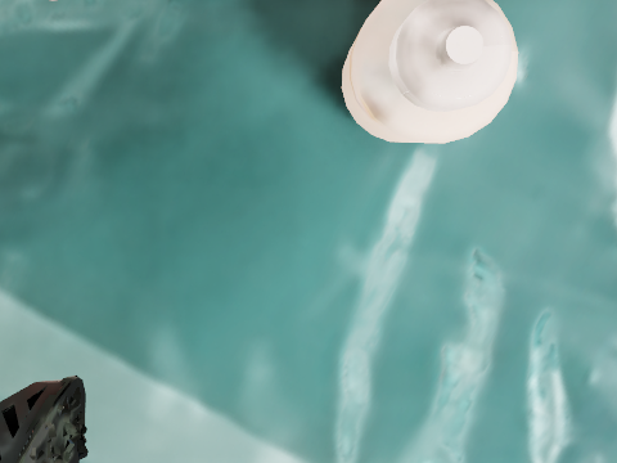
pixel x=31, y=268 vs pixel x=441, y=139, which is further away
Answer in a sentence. That's pixel x=31, y=268.
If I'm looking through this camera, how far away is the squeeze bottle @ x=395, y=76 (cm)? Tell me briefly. Somewhere near 17.9 centimetres.
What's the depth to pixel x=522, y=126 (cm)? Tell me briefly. Estimated at 25.9 centimetres.
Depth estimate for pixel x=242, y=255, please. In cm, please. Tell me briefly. Around 26.2 centimetres.
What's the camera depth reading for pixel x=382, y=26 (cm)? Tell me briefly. About 18.6 centimetres.
